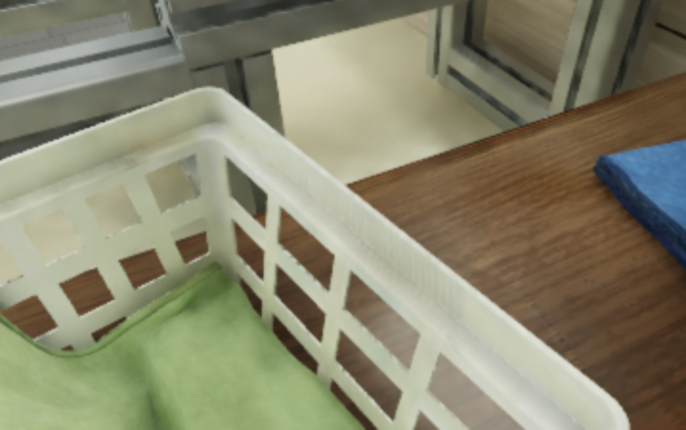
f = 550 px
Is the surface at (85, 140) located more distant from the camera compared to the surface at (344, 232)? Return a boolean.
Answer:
true
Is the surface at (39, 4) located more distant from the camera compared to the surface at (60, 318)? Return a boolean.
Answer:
true
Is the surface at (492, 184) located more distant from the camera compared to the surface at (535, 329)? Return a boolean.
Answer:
true
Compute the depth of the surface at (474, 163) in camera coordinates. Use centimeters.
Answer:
24 cm
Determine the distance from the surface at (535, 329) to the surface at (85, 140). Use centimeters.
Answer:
14 cm
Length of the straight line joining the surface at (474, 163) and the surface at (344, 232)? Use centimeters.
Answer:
13 cm
